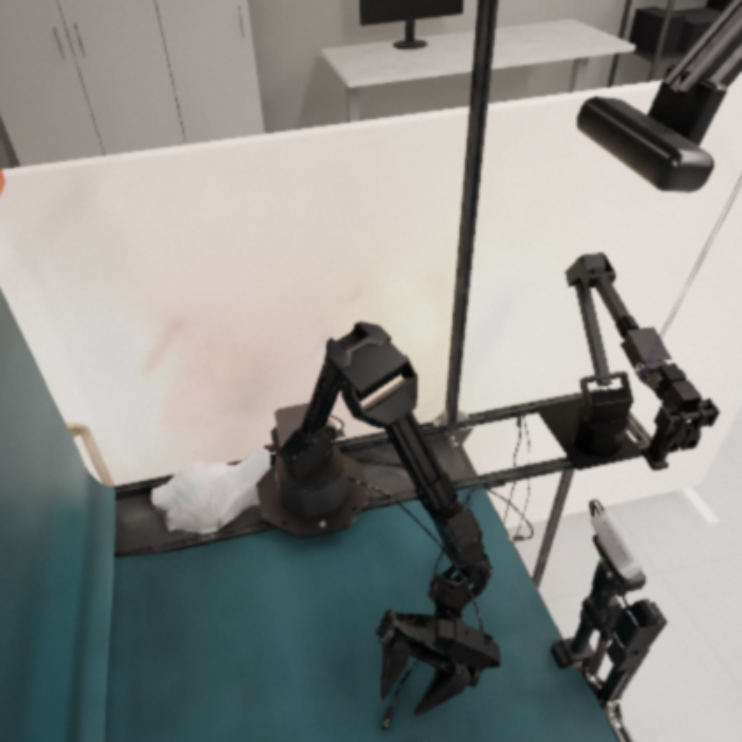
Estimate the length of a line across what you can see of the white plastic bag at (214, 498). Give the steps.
True size ≈ 12.1 cm
Opposite edges: (208, 463), (220, 527)
Apparent size = √((220 − 208)² + (527 − 463)²) = 65 px
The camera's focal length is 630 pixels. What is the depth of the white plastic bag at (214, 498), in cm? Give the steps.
Distance from the camera = focal length × true size ÷ apparent size = 630 × 12.1 ÷ 65 = 117.3 cm
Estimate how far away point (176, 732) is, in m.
0.900
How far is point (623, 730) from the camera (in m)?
0.875
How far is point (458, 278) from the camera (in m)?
1.067
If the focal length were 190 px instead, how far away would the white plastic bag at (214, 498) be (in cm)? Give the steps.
Distance from the camera = focal length × true size ÷ apparent size = 190 × 12.1 ÷ 65 = 35.4 cm
